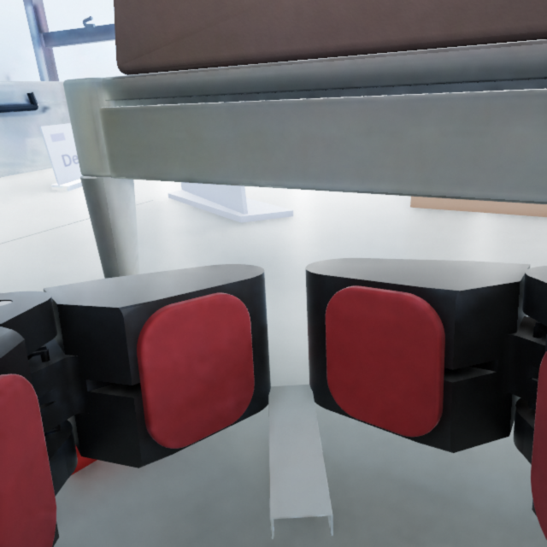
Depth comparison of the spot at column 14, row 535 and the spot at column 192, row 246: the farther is the spot at column 192, row 246.
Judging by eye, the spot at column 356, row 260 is 13.0 cm from the camera.
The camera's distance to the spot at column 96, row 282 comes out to 11.8 cm.
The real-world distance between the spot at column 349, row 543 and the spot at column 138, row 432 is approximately 8.1 cm.
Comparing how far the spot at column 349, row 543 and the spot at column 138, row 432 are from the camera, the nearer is the spot at column 138, row 432.
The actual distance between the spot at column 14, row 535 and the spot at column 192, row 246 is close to 36.1 cm.
